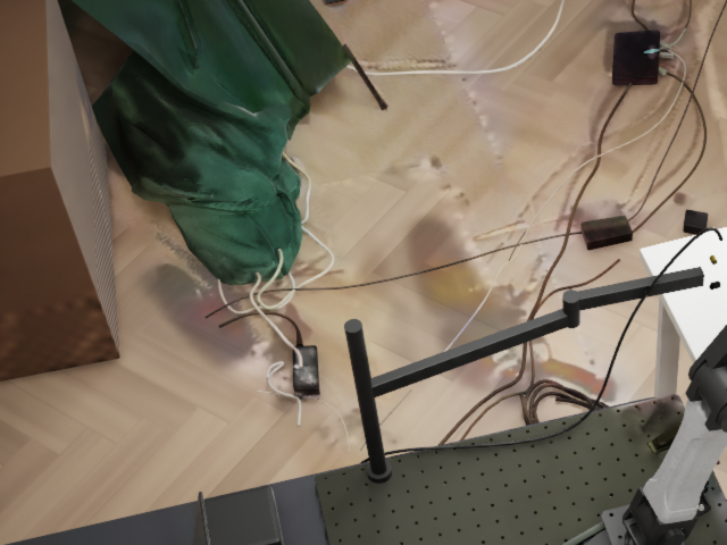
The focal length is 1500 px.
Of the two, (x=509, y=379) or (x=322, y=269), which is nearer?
(x=509, y=379)

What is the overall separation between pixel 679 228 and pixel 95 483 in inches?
59.83

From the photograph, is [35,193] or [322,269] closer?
[35,193]

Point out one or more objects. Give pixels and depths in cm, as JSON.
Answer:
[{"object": "power brick", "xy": [610, 236], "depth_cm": 363.4}, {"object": "power adapter", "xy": [306, 380], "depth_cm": 342.6}]

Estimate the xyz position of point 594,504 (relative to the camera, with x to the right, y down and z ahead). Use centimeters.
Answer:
(35.3, 35.4, 229.1)

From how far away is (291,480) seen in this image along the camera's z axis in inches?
94.13

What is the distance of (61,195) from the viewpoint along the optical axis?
318.0 centimetres

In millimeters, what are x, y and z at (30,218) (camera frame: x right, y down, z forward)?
(-711, -115, 3203)

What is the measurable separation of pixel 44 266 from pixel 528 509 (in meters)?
1.445

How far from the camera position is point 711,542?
222.7cm

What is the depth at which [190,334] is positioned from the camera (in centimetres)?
360.8

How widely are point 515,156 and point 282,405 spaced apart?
0.959m

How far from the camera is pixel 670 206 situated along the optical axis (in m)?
3.722

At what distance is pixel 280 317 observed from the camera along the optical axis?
3614 mm

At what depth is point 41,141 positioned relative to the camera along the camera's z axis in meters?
3.162

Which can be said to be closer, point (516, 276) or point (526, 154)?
point (516, 276)

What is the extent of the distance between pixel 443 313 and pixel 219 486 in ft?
2.235

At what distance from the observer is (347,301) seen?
3.626 m
